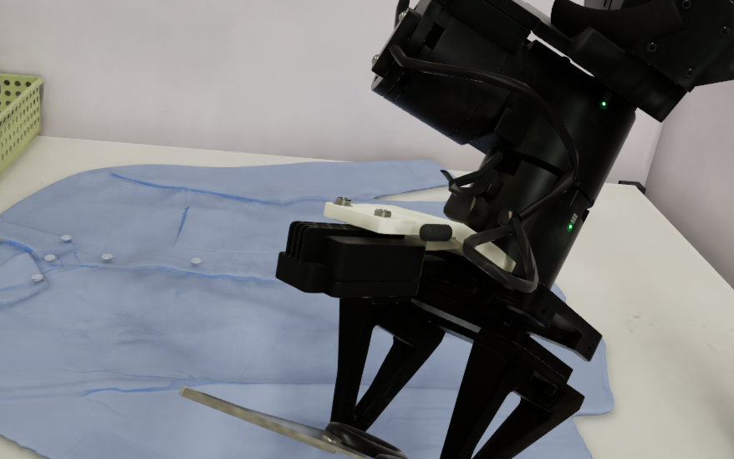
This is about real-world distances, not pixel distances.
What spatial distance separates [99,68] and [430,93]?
0.882 meters

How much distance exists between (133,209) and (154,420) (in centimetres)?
38.3

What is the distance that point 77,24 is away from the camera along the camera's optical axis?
3.504 ft

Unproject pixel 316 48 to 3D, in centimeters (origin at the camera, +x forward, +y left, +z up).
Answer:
(110.9, 7.4, 26.7)

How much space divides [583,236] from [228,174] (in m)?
0.490

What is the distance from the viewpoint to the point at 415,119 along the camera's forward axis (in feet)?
3.845

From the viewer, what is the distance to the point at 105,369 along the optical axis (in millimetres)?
631

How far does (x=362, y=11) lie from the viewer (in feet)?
3.578

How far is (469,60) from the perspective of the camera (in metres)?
0.335

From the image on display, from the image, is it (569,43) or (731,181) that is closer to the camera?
(569,43)

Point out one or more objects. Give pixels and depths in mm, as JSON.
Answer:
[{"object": "scissors", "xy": [368, 446], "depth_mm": 341}]

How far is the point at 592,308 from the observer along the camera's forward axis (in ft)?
2.744

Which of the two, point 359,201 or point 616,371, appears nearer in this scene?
point 616,371

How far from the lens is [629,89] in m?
0.322

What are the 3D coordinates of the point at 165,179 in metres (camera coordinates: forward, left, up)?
(0.982, 0.263, 0.065)

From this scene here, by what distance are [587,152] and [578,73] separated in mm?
38

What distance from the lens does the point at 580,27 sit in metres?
0.325

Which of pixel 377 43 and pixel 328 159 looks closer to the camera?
pixel 377 43
